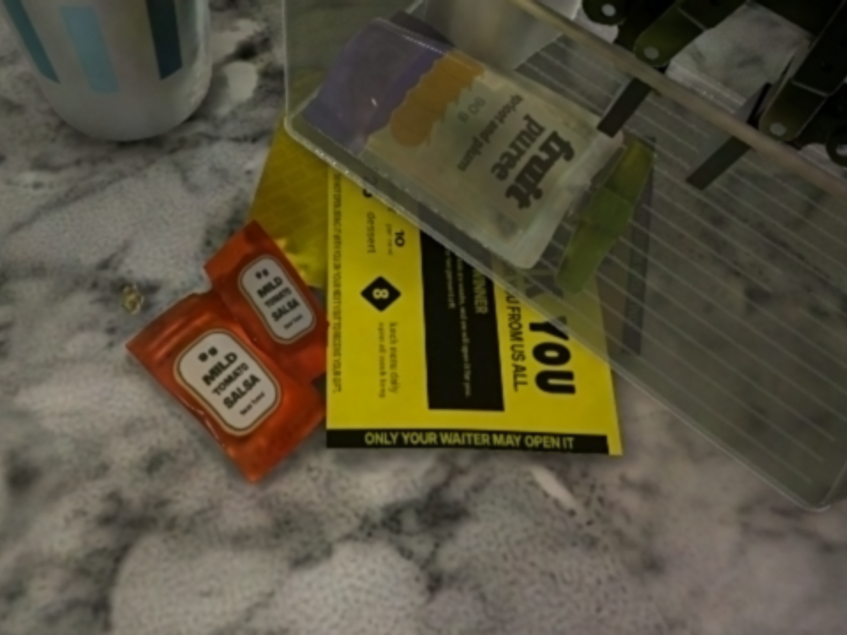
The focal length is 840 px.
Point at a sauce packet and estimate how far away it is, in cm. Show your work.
Position in the image: (265, 422)
Edge pixels: (167, 310), (295, 447)
Span in the image = √((295 − 167)² + (447 − 310)²) = 187 px
Actual span ≈ 7.0 cm
Depth = focal length × actual span ÷ span in the image = 840 × 7.0 ÷ 187 = 31.4 cm
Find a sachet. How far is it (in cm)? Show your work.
Position in the image: (283, 332)
Edge pixels: (241, 328), (306, 284)
Span in the image = √((306 − 241)² + (328 − 284)²) = 78 px
Actual span ≈ 3.0 cm
Depth = focal length × actual span ÷ span in the image = 840 × 3.0 ÷ 78 = 32.3 cm
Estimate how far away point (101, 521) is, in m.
0.277
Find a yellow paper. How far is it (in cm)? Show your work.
Position in the image: (297, 194)
Edge pixels: (254, 197), (328, 197)
Span in the image = 328 − 254 = 74 px
Actual span ≈ 2.9 cm
Depth = focal length × actual span ÷ span in the image = 840 × 2.9 ÷ 74 = 32.9 cm
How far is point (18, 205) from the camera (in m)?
0.327
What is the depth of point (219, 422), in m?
0.289
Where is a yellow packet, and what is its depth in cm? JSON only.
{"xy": [445, 348], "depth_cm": 30.5}
